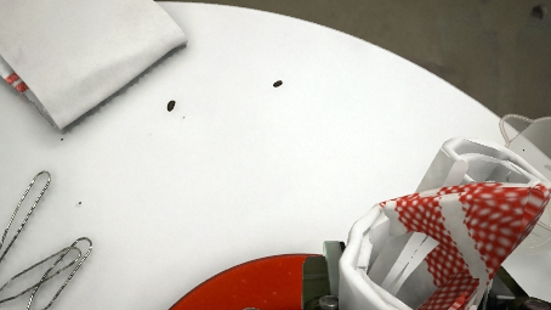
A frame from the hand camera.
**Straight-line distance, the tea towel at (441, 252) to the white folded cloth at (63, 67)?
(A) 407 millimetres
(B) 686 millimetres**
(A) 407 millimetres

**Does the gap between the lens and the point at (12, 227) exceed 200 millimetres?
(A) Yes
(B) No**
(A) Yes

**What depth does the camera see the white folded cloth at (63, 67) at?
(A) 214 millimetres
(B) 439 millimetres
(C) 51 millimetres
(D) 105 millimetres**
(B) 439 millimetres

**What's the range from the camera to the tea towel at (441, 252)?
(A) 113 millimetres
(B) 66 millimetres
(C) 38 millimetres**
(A) 113 millimetres

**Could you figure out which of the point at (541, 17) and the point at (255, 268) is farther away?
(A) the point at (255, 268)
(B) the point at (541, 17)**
(B) the point at (541, 17)

